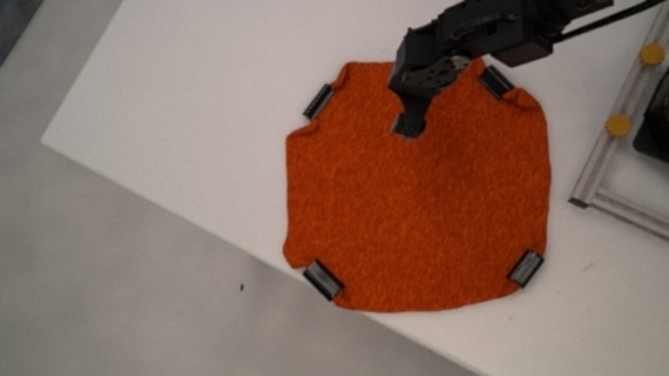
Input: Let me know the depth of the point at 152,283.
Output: ~1.44 m
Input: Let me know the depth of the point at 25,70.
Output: ~1.65 m
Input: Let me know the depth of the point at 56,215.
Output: ~1.53 m
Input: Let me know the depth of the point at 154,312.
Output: ~1.43 m
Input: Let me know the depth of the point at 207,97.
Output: ~0.72 m
